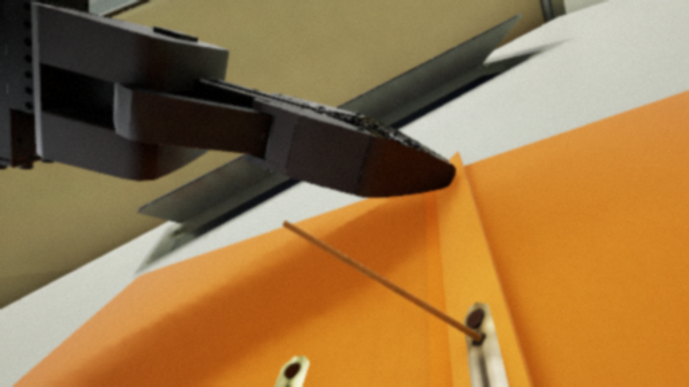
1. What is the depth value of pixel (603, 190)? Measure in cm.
~12.3 cm
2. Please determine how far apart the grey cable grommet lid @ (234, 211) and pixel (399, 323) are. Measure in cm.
~36.0 cm
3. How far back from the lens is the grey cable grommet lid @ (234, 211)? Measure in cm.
~43.2 cm
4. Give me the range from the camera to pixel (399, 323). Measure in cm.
~10.9 cm
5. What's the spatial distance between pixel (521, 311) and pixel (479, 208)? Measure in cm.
~6.1 cm
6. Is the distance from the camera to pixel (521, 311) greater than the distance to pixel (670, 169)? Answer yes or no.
no
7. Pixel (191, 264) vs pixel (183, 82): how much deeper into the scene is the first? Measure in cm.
~11.8 cm
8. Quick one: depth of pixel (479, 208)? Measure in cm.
~14.8 cm
